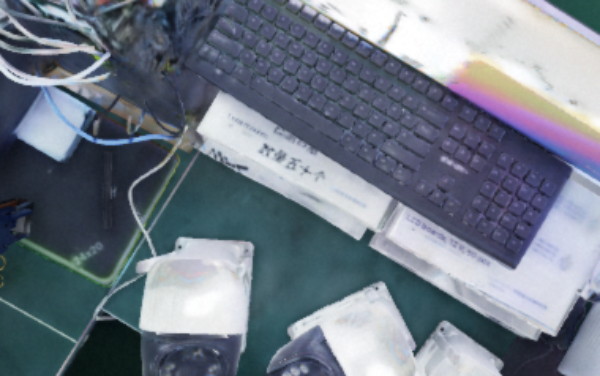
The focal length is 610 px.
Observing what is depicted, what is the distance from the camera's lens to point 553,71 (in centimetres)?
50.3

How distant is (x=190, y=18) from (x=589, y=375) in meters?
0.626

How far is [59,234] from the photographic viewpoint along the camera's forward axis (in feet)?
2.639

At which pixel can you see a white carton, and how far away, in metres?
[572,251], 0.716 metres

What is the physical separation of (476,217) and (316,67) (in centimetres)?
25.2

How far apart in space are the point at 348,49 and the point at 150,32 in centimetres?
22.2

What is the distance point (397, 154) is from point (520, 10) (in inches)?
11.07

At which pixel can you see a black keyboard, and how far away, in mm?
[307, 75], 709 mm

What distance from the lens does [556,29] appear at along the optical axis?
0.435 m

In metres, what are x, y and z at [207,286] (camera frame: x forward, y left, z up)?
(0.633, 0.094, -0.101)

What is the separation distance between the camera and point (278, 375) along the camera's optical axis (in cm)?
64.7

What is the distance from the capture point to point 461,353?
0.696 m

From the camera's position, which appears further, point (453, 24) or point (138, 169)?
point (138, 169)

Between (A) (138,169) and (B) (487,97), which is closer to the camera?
(B) (487,97)

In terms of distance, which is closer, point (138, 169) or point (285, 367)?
point (285, 367)

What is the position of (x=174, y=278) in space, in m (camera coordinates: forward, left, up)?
(0.633, 0.128, -0.093)

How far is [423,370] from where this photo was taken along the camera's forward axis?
2.553 ft

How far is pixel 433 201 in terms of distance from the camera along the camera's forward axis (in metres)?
0.700

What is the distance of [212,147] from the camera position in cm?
78.2
